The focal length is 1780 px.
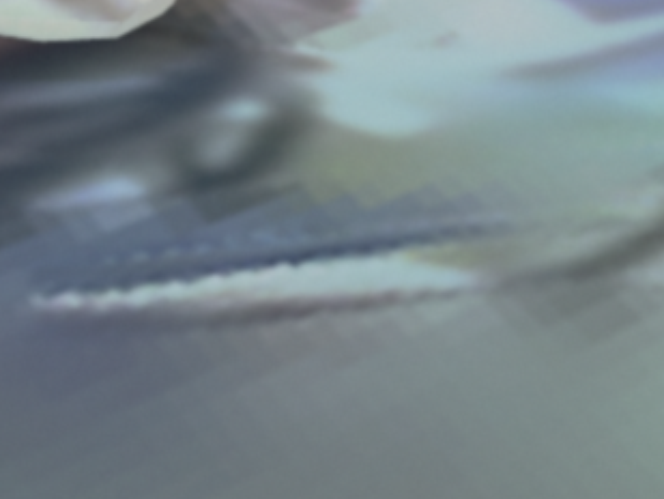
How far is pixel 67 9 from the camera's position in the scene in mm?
188

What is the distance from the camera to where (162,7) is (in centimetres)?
19.5

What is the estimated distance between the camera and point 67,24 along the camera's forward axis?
189 millimetres

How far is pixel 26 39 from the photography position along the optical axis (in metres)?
0.20
